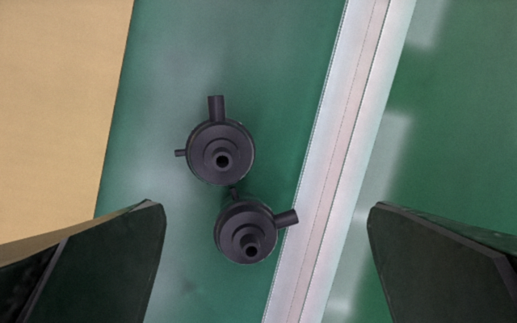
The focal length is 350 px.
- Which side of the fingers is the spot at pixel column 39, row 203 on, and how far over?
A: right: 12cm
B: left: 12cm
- B
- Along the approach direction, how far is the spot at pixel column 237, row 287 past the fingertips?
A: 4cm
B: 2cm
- A
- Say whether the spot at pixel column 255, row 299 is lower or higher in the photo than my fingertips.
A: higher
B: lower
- B
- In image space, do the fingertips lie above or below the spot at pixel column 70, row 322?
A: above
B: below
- A
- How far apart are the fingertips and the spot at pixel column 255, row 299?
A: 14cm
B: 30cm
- A
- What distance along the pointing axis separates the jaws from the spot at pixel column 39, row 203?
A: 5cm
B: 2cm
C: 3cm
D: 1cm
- A
